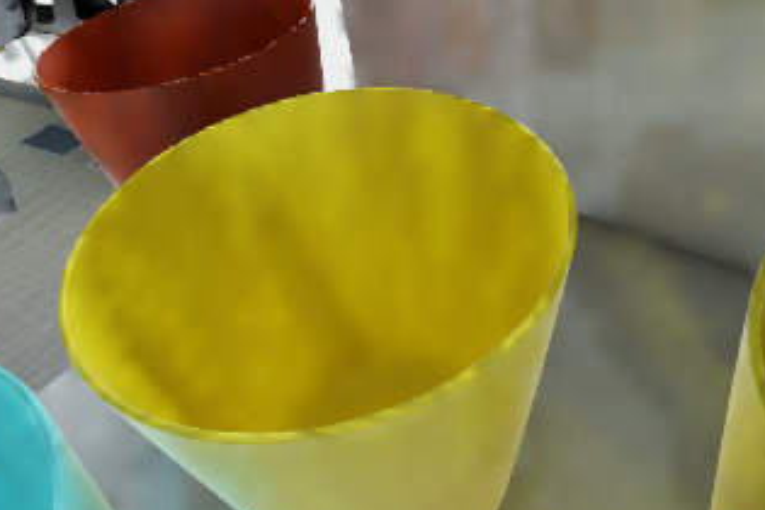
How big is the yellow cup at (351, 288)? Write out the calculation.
Actual span ≈ 7.7 cm
Edges: (204, 485), (488, 107)
Span in pixels = √((488 − 204)² + (485 − 107)²) = 473 px
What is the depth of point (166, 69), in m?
0.199
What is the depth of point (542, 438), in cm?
14.3
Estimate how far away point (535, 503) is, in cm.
13.2
